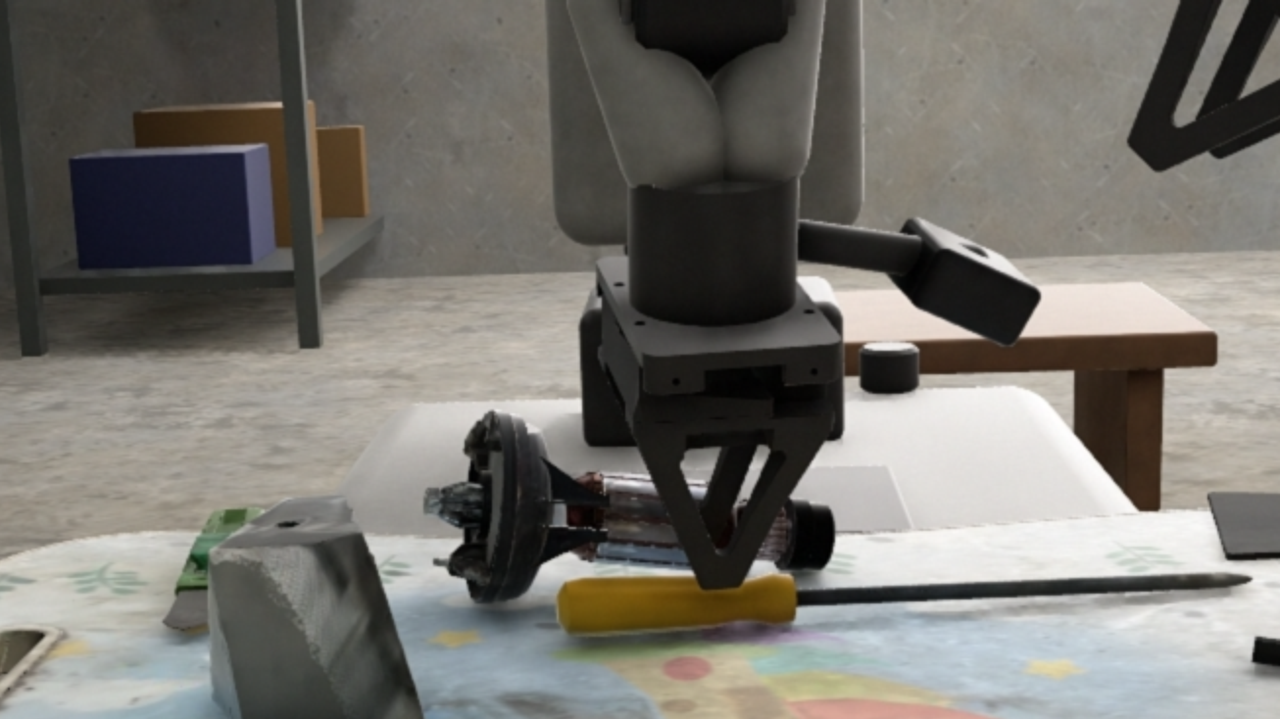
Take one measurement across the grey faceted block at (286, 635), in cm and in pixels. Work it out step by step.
True size ≈ 6.4 cm
Edge pixels: (209, 661), (387, 603)
Apparent size = √((387 − 209)² + (661 − 603)²) = 187 px
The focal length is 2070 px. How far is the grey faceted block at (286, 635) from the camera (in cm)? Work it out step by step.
Distance = focal length × true size ÷ apparent size = 2070 × 6.4 ÷ 187 = 70.8 cm
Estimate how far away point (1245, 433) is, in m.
2.138
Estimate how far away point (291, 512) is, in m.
0.689
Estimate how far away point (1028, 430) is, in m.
1.264
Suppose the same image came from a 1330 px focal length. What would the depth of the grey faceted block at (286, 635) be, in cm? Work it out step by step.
Distance = focal length × true size ÷ apparent size = 1330 × 6.4 ÷ 187 = 45.5 cm
